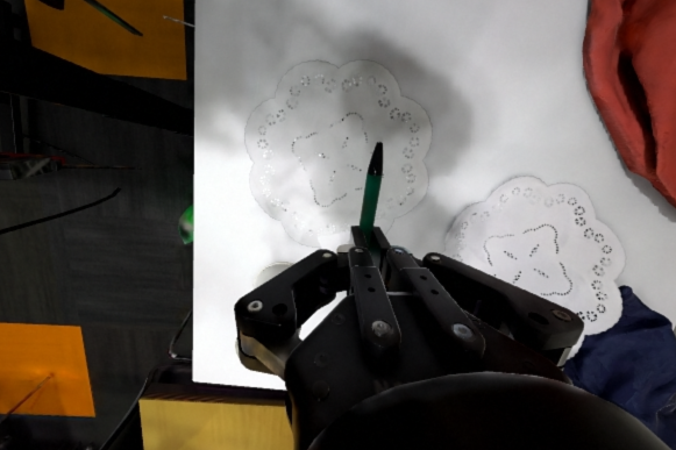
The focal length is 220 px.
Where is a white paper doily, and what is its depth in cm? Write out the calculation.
Position in the image: (310, 119)
Opposite edges: (268, 215), (401, 93)
Span in the image = √((401 − 268)² + (215 − 93)²) = 180 px
Actual span ≈ 23.4 cm
Depth = focal length × actual span ÷ span in the image = 220 × 23.4 ÷ 180 = 28.6 cm
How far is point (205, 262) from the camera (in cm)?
32.6
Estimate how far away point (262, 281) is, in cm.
29.1
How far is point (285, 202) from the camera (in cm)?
30.9
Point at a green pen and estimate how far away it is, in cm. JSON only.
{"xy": [375, 175], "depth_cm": 13.6}
